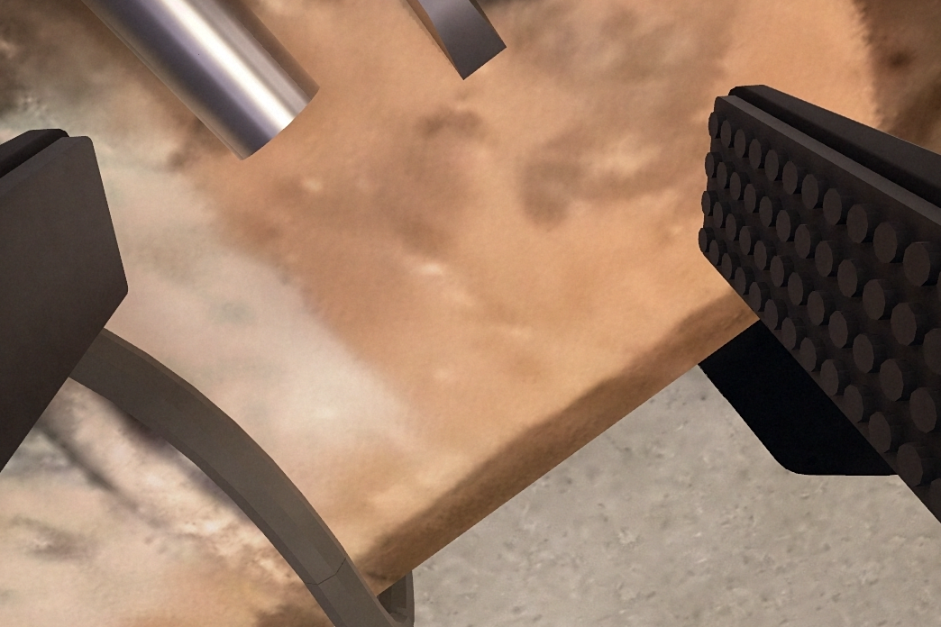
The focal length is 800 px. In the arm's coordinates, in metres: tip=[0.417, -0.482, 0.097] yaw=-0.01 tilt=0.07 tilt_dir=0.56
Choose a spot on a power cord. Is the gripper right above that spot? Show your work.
Power cord: pixel (353, 617)
Where the gripper would land: (393, 106)
Gap right in the image ≈ -0.018 m
Gap up in the image ≈ -0.099 m
Image right, in the arm's axes = (cos(yaw), sin(yaw)) = (cos(-0.01), sin(-0.01)) = (1.000, -0.010)
Image up, in the arm's axes = (-sin(yaw), cos(yaw)) = (0.010, 1.000)
Move = gap right × image right + gap up × image up = -0.018 × (1.000, -0.010) + (-0.099) × (0.010, 1.000) = (-0.019, -0.099) m
New position = tip + move = (0.417, -0.482) + (-0.019, -0.099) = (0.398, -0.581) m
Length of the move = √((-0.019)² + (-0.099)²) = 0.101 m
Lined up (within 0.02 m)? 0.101 ≥ 0.02, so no
